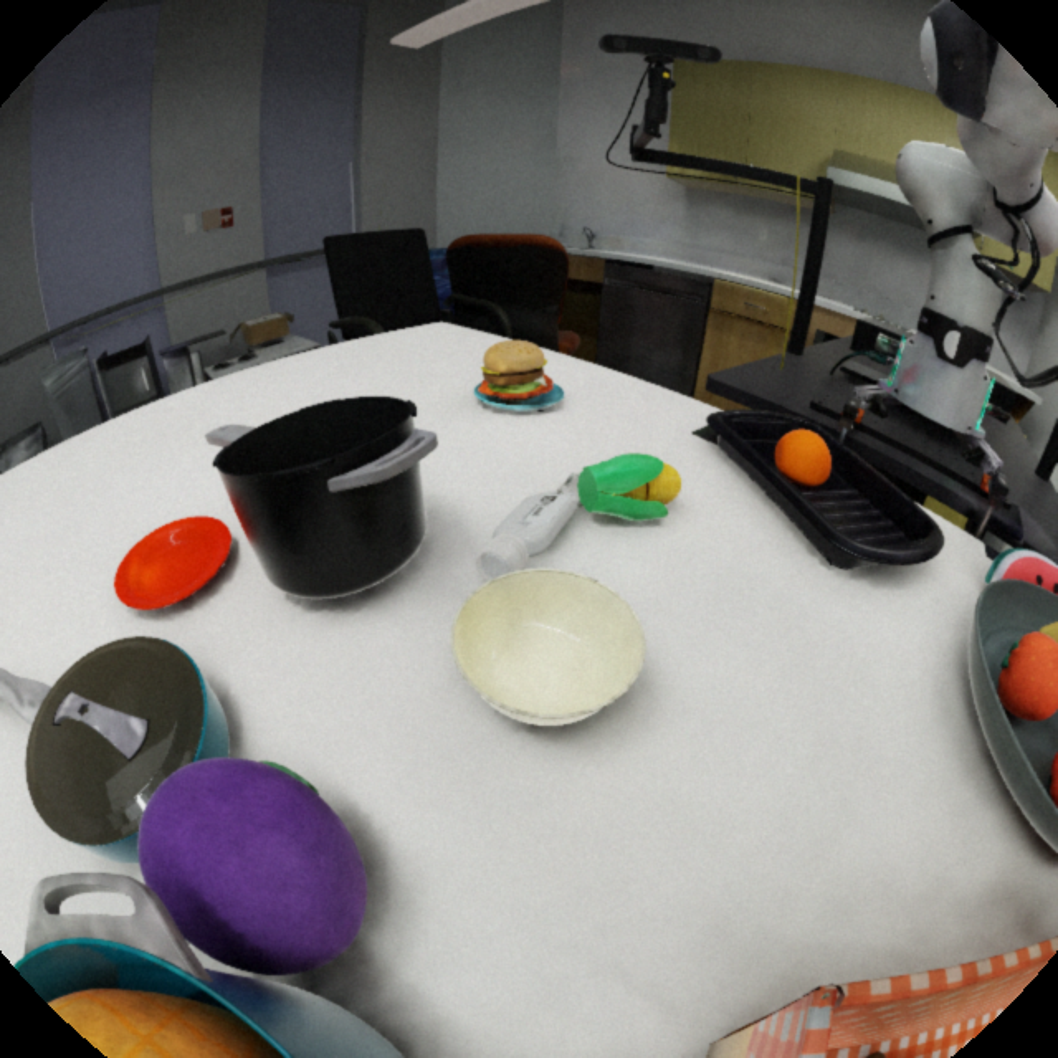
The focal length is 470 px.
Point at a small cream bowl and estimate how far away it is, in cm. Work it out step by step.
Pixel: (516, 614)
Edges: (487, 582), (608, 703)
Apparent size = √((608 - 487)² + (703 - 582)²) = 171 px
Real size ≈ 7.9 cm
Distance = focal length × real size / apparent size = 470 × 7.9 / 171 = 21.7 cm
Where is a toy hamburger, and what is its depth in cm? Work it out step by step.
Pixel: (505, 376)
Edges: (482, 371), (543, 371)
Apparent size = 543 - 482 = 61 px
Real size ≈ 6.4 cm
Distance = focal length × real size / apparent size = 470 × 6.4 / 61 = 49.3 cm
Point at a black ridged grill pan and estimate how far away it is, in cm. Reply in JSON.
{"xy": [855, 514], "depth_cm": 34.5}
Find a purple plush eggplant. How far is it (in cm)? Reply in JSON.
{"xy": [219, 873], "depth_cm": 7.9}
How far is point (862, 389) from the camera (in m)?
0.51
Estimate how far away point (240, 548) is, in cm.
28.0
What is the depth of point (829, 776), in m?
0.17
